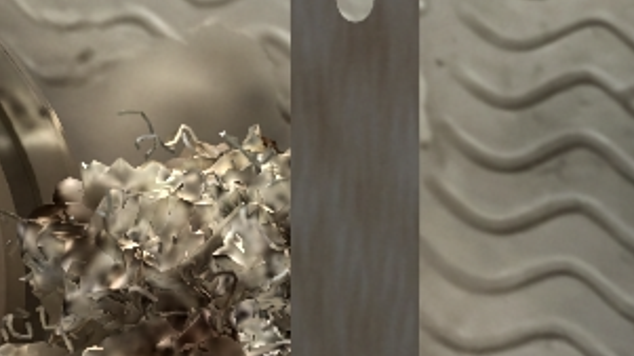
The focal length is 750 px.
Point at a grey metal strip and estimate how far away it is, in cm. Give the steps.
Pixel: (352, 121)
Edge pixels: (291, 270), (419, 270)
Size in pixels = 419 - 291 = 128 px
Physical size ≈ 2.7 cm
Depth = focal length × physical size / size in pixels = 750 × 2.7 / 128 = 15.8 cm
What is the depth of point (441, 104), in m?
0.229
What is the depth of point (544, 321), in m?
0.219
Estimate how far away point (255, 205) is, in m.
0.171
